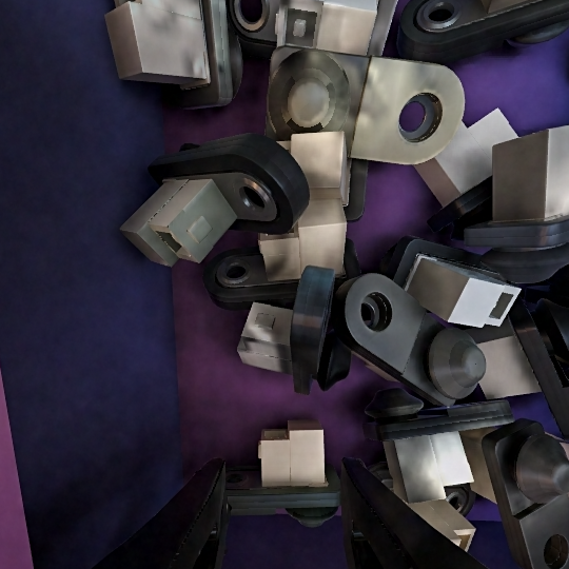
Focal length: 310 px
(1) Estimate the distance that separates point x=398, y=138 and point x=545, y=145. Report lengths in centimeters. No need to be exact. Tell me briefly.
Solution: Straight-line distance, point x=398, y=138 to point x=545, y=145: 3 cm.
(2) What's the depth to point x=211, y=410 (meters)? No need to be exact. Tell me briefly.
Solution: Measured from the camera, point x=211, y=410 is 0.11 m away.
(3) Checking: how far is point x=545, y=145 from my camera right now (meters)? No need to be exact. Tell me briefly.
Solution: Point x=545, y=145 lies at roughly 0.07 m from the camera.
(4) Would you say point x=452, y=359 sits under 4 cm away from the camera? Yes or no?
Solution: no
